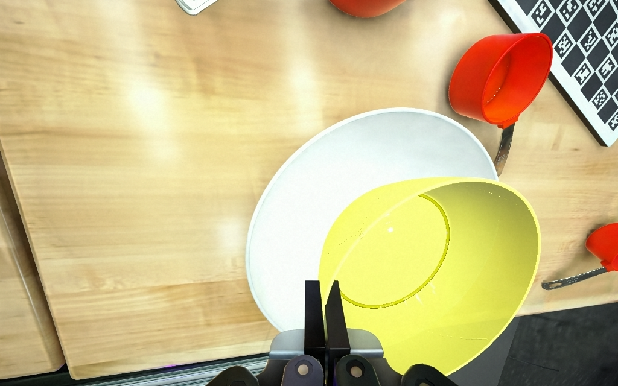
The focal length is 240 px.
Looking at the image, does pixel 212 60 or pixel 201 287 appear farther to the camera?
pixel 201 287

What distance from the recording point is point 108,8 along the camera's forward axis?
150mm

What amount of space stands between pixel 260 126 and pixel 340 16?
9.9 centimetres

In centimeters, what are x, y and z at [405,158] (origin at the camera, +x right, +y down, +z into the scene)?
(7.3, -2.6, 18.5)

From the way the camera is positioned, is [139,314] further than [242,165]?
Yes

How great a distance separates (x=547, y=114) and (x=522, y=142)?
35mm

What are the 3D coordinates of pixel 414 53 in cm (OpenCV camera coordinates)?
(8.6, -11.3, 19.8)

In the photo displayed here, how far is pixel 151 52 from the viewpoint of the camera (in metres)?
0.161

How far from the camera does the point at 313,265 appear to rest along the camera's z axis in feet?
0.680

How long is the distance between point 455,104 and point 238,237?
21.8 centimetres

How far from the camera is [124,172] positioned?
0.589ft

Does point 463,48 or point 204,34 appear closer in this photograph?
point 204,34

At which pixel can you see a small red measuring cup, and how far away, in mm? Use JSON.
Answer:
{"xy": [608, 245], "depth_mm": 294}

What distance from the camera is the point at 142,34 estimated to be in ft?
0.515

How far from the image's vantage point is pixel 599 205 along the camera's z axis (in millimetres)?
304

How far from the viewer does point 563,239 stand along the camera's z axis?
0.310 m

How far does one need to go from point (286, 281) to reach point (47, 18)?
223mm

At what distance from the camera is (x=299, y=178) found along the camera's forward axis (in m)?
0.165
